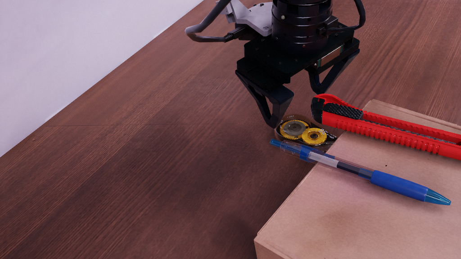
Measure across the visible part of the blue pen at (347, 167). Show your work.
Actual size ~ 14.6 cm
Edges: (270, 141), (450, 203)
Size in the image = sqrt((450 - 270)**2 + (203 - 141)**2) = 190 px
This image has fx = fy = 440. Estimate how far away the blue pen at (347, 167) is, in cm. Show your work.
Depth = focal length * actual size / size in the image = 440 * 14.6 / 190 = 33.8 cm
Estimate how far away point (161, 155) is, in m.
0.55
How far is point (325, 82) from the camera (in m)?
0.51
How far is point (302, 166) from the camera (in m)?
0.51
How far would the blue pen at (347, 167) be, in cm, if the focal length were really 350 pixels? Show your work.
Depth = focal length * actual size / size in the image = 350 * 14.6 / 190 = 26.9 cm
